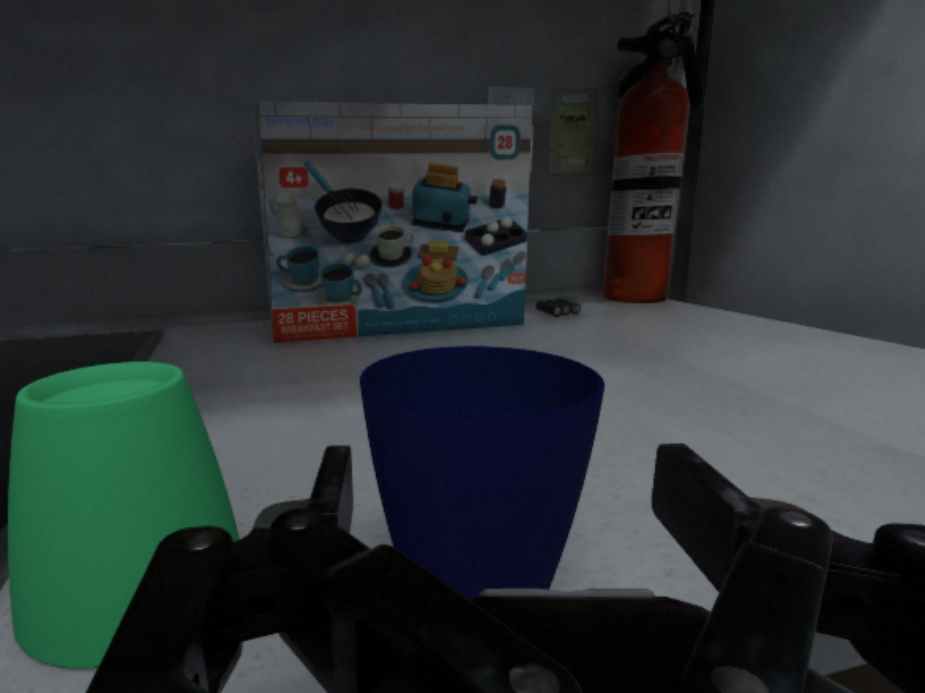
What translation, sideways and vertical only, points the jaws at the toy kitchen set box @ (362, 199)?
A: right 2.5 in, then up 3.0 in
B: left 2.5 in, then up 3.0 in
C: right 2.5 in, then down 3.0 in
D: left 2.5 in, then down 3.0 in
B
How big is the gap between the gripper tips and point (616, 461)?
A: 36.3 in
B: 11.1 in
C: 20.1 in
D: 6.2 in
D
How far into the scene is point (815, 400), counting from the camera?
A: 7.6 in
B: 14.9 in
B
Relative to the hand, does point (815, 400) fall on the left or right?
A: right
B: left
A
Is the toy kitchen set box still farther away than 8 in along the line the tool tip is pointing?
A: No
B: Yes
B
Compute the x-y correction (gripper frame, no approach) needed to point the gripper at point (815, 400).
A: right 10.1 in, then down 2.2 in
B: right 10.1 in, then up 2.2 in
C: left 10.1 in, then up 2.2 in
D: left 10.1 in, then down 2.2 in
A
